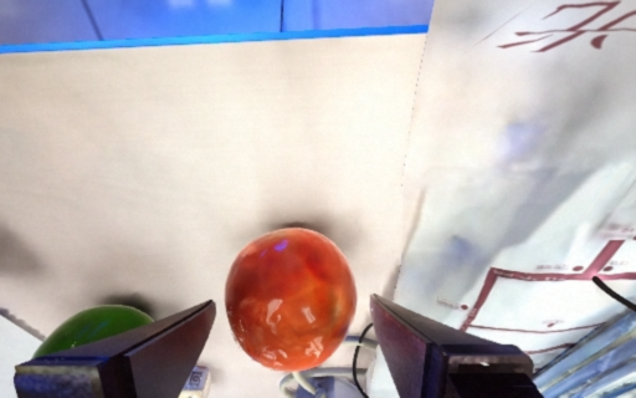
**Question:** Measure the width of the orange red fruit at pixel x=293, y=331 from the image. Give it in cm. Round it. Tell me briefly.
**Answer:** Something like 7cm.

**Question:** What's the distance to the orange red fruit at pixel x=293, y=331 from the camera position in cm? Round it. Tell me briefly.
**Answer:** About 13cm from the camera.

